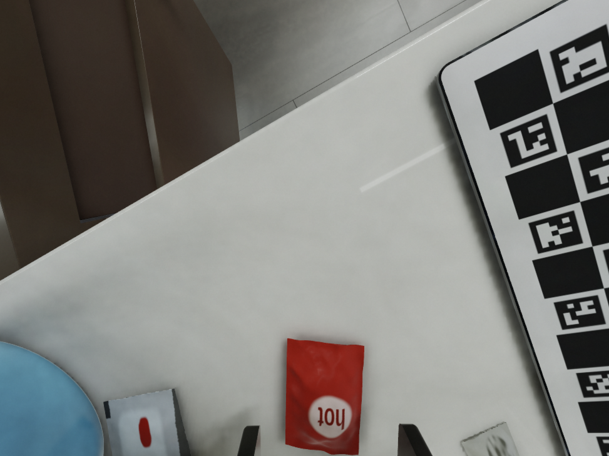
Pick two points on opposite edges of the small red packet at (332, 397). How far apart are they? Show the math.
True size ≈ 3.9 cm
Edges: (286, 395), (361, 399)
Apparent size = √((361 − 286)² + (399 − 395)²) = 75 px
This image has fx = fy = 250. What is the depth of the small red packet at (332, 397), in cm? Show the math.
Depth = focal length × true size ÷ apparent size = 250 × 3.9 ÷ 75 = 13.0 cm
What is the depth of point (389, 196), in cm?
11.5
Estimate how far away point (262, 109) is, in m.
0.921
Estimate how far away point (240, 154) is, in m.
0.112
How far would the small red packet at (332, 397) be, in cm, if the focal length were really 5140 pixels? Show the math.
Depth = focal length × true size ÷ apparent size = 5140 × 3.9 ÷ 75 = 267.3 cm
